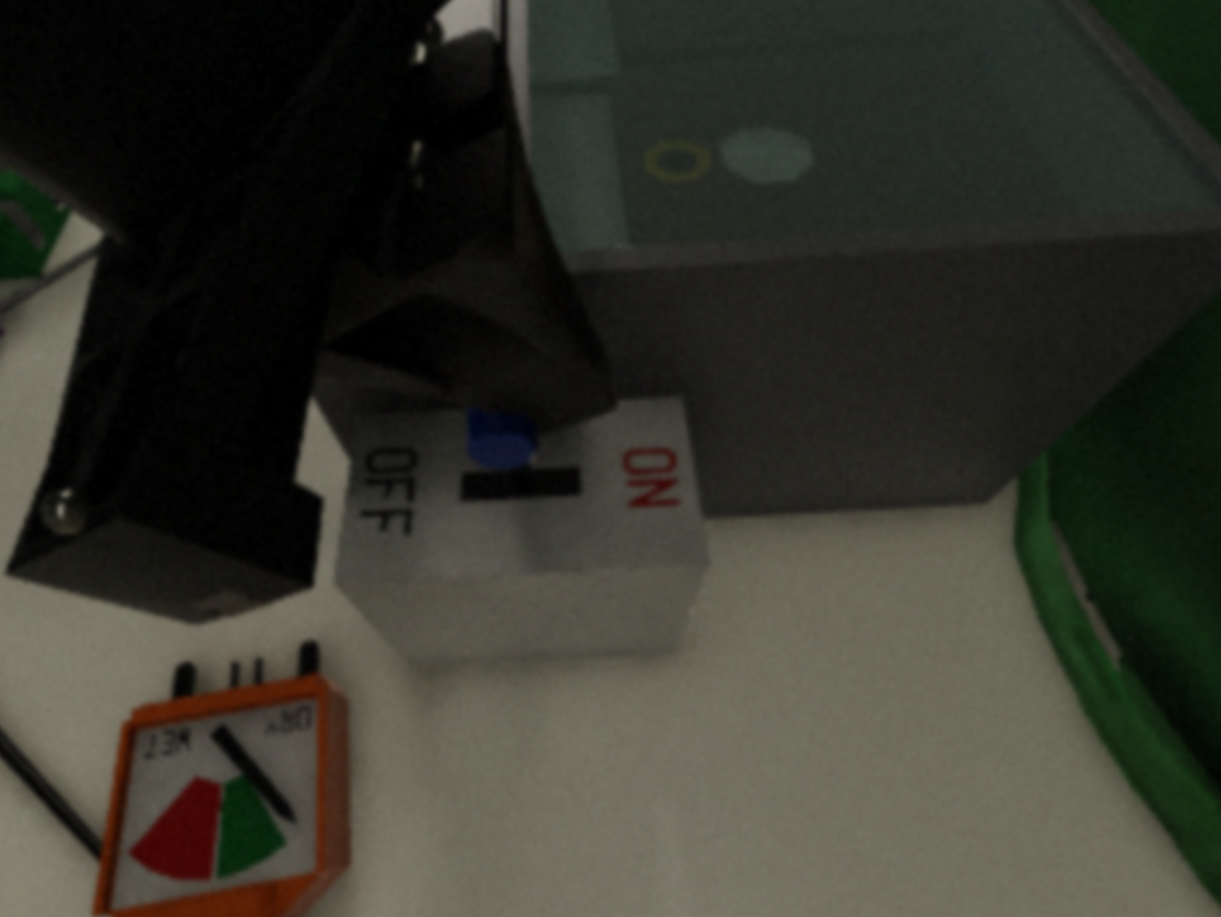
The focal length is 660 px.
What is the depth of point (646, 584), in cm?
19.1
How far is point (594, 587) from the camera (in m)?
0.192
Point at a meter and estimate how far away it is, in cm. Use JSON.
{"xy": [194, 863], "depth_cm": 21.1}
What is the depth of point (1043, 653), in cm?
25.0
